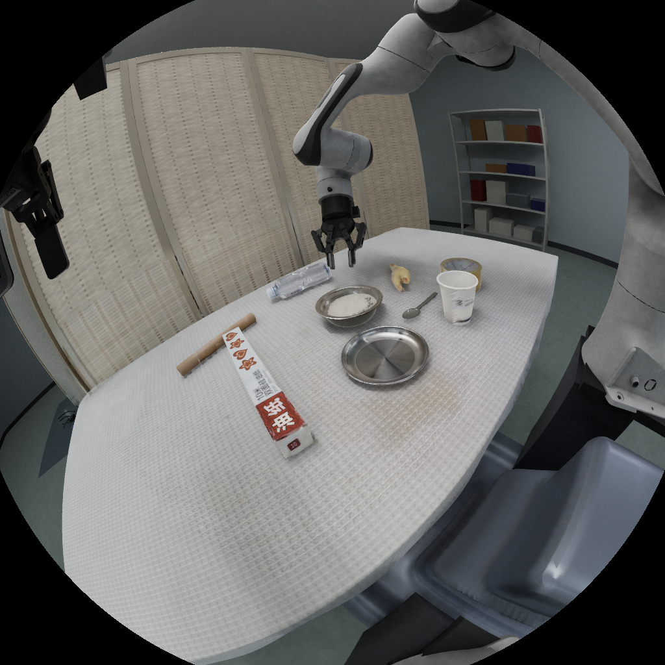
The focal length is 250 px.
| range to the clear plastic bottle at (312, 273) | 0.654 metres. |
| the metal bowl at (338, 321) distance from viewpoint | 0.465 metres. |
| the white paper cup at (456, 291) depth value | 0.372 metres. |
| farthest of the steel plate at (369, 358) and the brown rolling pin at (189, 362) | The brown rolling pin. |
